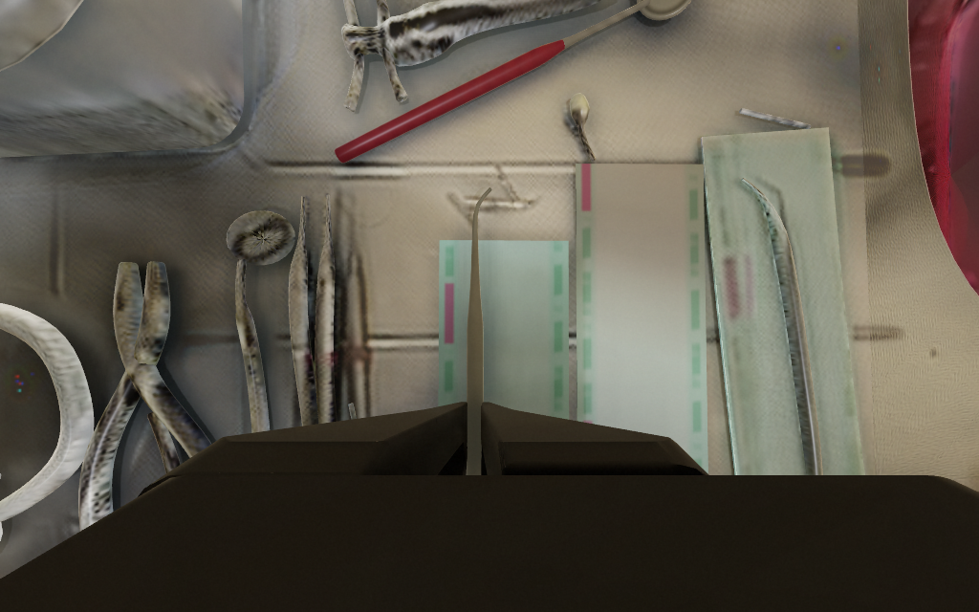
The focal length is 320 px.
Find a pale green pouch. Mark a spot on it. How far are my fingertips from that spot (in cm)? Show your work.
Where the fingertips would meet: at (475, 423), depth ~ 10.4 cm
Pale green pouch: at (749, 241), depth ~ 12.3 cm
Ahead = object depth - fingertip depth = 12.3 - 10.4 = 1.9 cm
Right of the fingertips ~ 10.4 cm
Down from the fingertips ~ -6.2 cm
Straight-line distance = sqrt(ahead**2 + right**2 + down**2) = sqrt(1.9**2 + 10.4**2 + (-6.2)**2) = 12.3 cm
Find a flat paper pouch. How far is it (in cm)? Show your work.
Location: (650, 364)
Opposite edges: (576, 318), (705, 318)
Size in the image = 705 - 576 = 129 px
True size ~ 4.9 cm
Distance = focal length * true size / size in the image = 320 * 4.9 / 129 = 12.2 cm
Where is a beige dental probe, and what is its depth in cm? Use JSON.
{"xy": [473, 454], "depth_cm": 9.9}
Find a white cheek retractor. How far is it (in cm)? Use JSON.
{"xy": [13, 321], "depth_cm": 11.1}
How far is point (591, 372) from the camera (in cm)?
12.2
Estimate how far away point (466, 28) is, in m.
0.117
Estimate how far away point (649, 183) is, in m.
0.124
